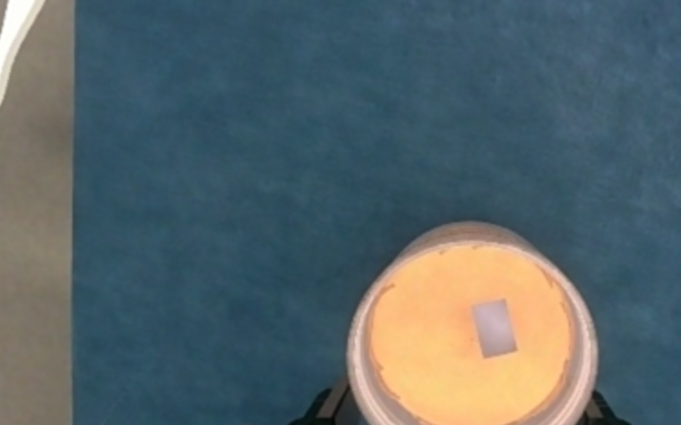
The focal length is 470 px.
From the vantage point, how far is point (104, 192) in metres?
0.252

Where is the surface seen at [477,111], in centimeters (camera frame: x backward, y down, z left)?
(-20.4, -4.4, -6.2)

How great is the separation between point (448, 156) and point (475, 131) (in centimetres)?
1.6

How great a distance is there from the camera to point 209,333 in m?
0.245

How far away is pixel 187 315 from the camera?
24.7cm

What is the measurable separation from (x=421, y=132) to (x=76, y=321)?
0.190 meters

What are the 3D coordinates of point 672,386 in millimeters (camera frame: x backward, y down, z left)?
(-186, 83, -160)

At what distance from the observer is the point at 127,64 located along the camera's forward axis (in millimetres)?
243

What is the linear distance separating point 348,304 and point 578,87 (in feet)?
0.470

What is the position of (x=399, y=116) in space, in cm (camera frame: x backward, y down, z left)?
(-21.3, -4.1, -2.9)

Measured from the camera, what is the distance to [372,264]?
0.727 ft

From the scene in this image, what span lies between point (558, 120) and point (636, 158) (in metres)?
0.039

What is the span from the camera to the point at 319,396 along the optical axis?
0.184 metres

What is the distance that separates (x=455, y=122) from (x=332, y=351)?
0.123 meters

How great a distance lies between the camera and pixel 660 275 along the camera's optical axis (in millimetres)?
186

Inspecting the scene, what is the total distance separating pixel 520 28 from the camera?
0.197 meters

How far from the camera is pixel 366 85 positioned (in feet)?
0.709
